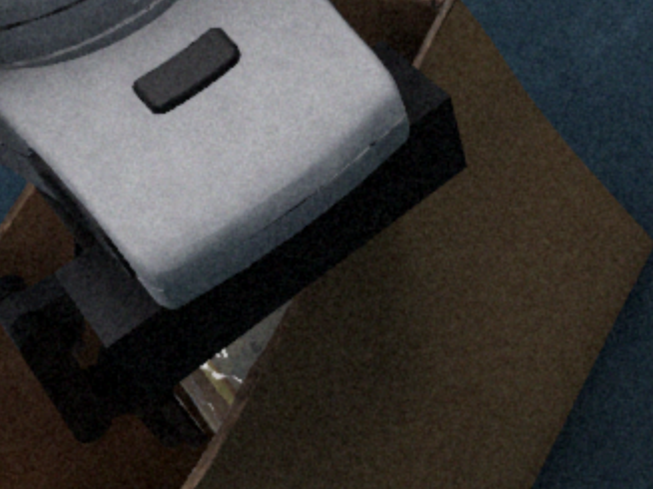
Q: Please verify whether the lens is less than 100 mm from the point at x=194, y=148. Write 1 for yes and 0 for no.
A: 0
Q: Tell me how far into the scene the point at x=188, y=22 sits, measured from the camera.
A: It's about 226 mm away.
Q: So how far away from us is the point at x=420, y=144 in this picture?
A: I'd say 248 mm.
Q: Based on this photo, what's the distance between the point at x=560, y=400 and the point at x=420, y=144?
A: About 177 mm.
